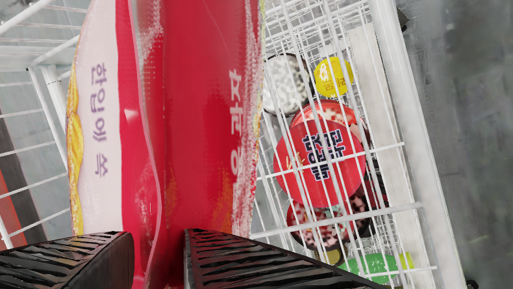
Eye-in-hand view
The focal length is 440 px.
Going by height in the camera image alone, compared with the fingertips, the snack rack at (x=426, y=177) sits higher.
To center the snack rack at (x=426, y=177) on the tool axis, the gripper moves 5.7 inches right and 1.0 inches down.
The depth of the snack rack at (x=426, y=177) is 10.5 inches.
